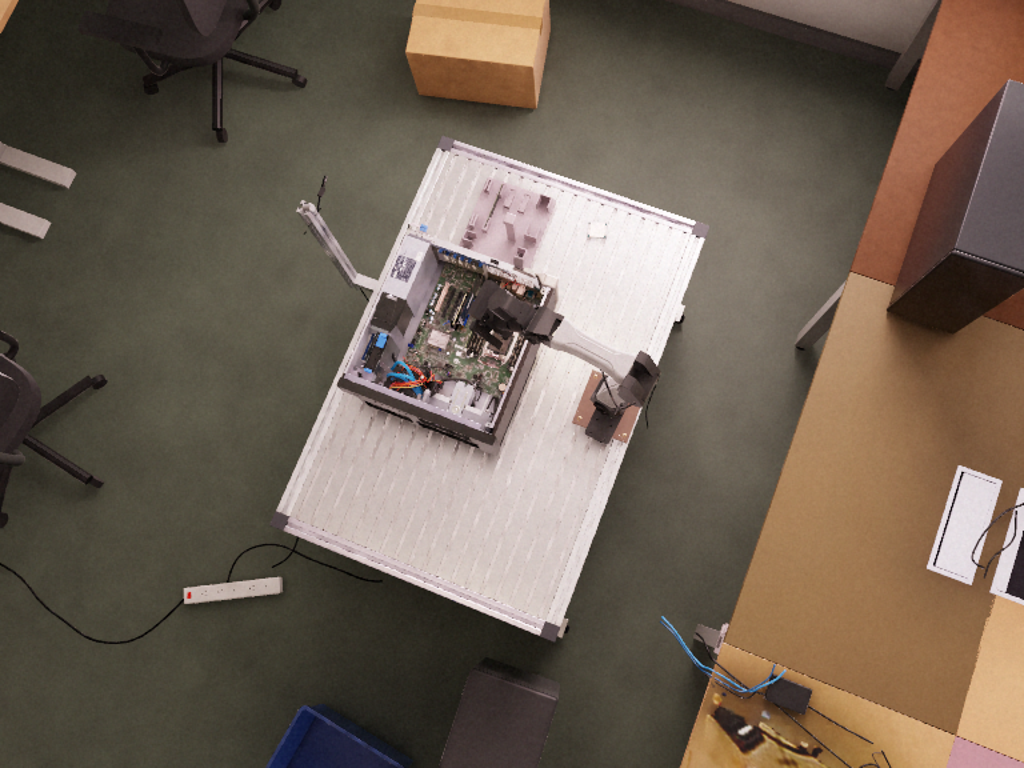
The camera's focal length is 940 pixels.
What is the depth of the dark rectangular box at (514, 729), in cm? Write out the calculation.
Actual size ~ 26.9 cm
Opposite edges: (457, 710), (546, 740)
Apparent size = sqrt((546 - 457)**2 + (740 - 710)**2) = 94 px
Depth = focal length * actual size / apparent size = 940 * 26.9 / 94 = 269.0 cm
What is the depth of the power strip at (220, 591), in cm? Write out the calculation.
Actual size ~ 34.4 cm
Opposite edges: (184, 596), (282, 584)
Apparent size = sqrt((282 - 184)**2 + (596 - 584)**2) = 99 px
Depth = focal length * actual size / apparent size = 940 * 34.4 / 99 = 326.6 cm
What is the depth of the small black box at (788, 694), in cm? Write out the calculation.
Actual size ~ 11.0 cm
Opposite edges: (766, 685), (809, 702)
Apparent size = sqrt((809 - 766)**2 + (702 - 685)**2) = 46 px
Depth = focal length * actual size / apparent size = 940 * 11.0 / 46 = 224.8 cm
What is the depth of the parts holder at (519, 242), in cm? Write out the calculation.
Actual size ~ 20.7 cm
Opposite edges: (474, 209), (542, 236)
Apparent size = sqrt((542 - 474)**2 + (236 - 209)**2) = 73 px
Depth = focal length * actual size / apparent size = 940 * 20.7 / 73 = 266.5 cm
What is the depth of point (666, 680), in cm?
310.9
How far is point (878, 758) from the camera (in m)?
2.33
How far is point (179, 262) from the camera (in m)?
3.53
